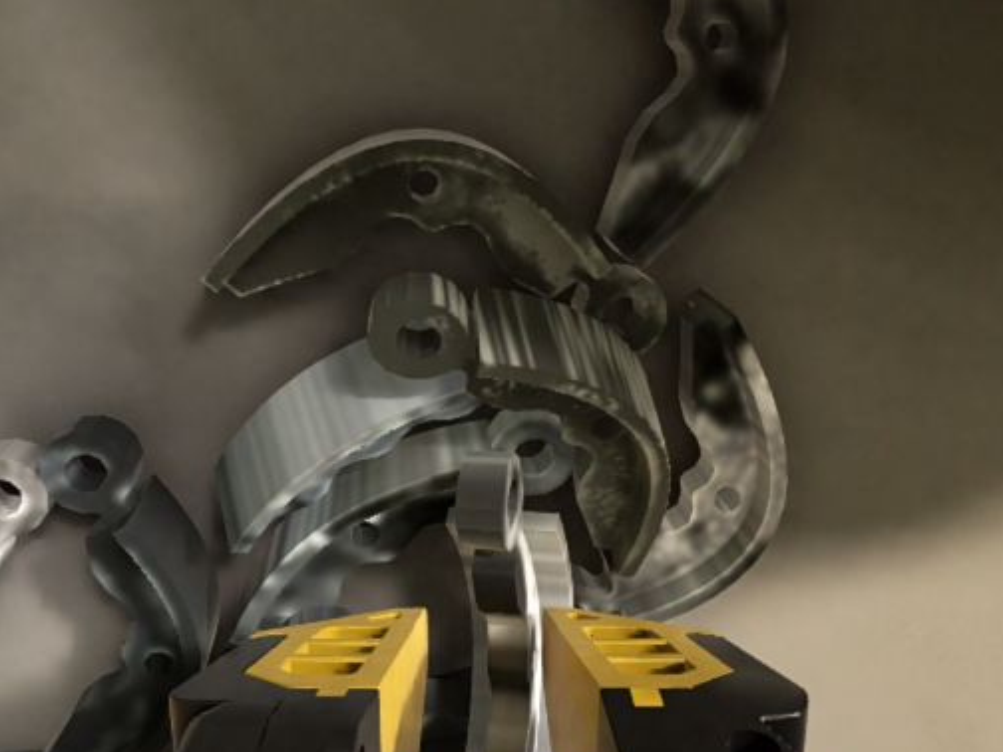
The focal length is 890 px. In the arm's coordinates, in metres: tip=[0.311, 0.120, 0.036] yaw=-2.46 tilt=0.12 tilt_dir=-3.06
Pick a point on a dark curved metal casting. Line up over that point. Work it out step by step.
Dark curved metal casting: at (122, 739)
Spot straight below the gripper: (477, 600)
Error right in the image ≈ -0.074 m
Error up in the image ≈ -0.028 m
Image right, in the arm's axes = (cos(yaw), sin(yaw)) = (cos(-2.46), sin(-2.46)) = (-0.777, -0.630)
Image up, in the arm's axes = (-sin(yaw), cos(yaw)) = (0.630, -0.777)
Move = error right × image right + error up × image up = -0.074 × (-0.777, -0.630) + (-0.028) × (0.630, -0.777) = (0.040, 0.068) m
New position = tip + move = (0.311, 0.120) + (0.040, 0.068) = (0.351, 0.188) m
Length of the move = √(0.040² + 0.068²) = 0.079 m
Lined up before moving (within 0.02 m)? 0.079 ≥ 0.02, so no
